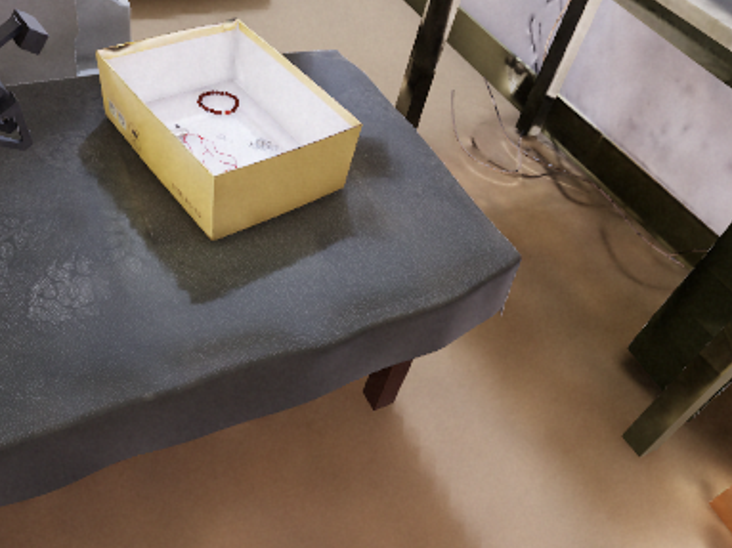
> how far is the point at (234,337) from the point at (169,316) in real life
My estimate is 82 millimeters.
> distance from camera to the point at (234,337)?
That's 831 millimeters.
> What distance separates the point at (335,348) from the camera?
Estimated at 864 millimeters.
> what is distance of the point at (369,337) to the camera
901 millimeters.
